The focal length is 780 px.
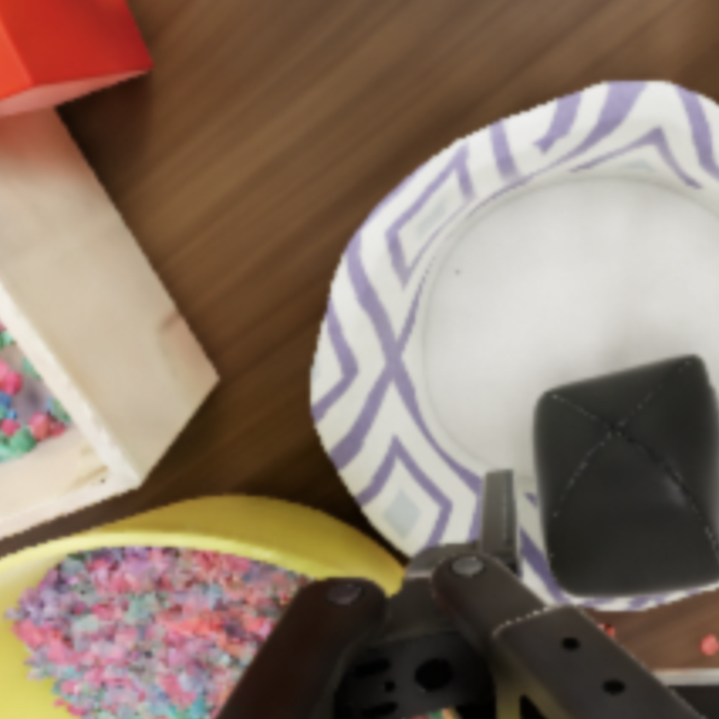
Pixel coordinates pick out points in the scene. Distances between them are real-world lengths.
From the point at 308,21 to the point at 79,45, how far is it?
0.054 m

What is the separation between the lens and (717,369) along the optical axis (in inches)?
8.49

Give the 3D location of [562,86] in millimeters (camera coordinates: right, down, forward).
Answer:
(51, -66, 198)

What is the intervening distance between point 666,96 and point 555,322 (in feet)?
0.229

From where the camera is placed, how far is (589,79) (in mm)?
197

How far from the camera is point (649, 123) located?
0.169 meters

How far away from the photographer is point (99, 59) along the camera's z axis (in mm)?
186

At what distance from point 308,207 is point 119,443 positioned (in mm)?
80

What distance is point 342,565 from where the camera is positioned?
193mm

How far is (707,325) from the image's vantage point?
211mm

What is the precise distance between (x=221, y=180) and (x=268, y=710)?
15.9 centimetres

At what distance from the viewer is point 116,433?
0.611ft

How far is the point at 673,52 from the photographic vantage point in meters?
0.191

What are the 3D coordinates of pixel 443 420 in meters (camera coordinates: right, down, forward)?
(0.026, 0.019, 0.233)

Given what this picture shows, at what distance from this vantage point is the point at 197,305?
9.29 inches

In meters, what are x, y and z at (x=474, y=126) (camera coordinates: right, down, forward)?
(0.031, -0.057, 0.205)
